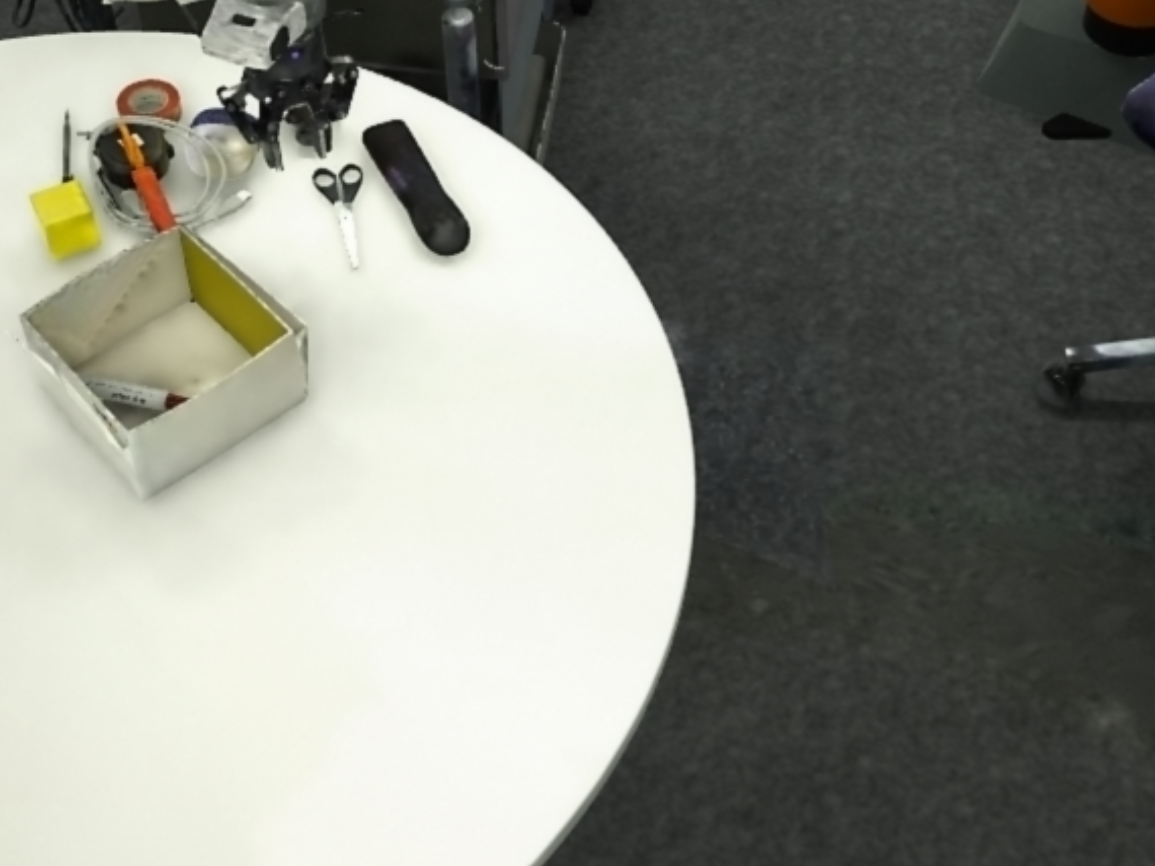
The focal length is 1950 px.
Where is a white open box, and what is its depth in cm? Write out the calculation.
Pixel: (242, 380)
Edges: (68, 417), (265, 290)
Apparent size = sqrt((265 - 68)^2 + (417 - 290)^2) = 234 px
Physical size ≈ 21.2 cm
Distance from the camera = focal length * physical size / apparent size = 1950 * 21.2 / 234 = 176.7 cm
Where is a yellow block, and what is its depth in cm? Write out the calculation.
Pixel: (65, 234)
Edges: (55, 186), (76, 252)
Apparent size = sqrt((76 - 55)^2 + (252 - 186)^2) = 69 px
Physical size ≈ 6.7 cm
Distance from the camera = focal length * physical size / apparent size = 1950 * 6.7 / 69 = 189.3 cm
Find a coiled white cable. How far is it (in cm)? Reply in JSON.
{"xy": [114, 122], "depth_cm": 198.2}
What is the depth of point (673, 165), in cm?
304.3
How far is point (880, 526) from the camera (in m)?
2.610
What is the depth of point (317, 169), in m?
2.005
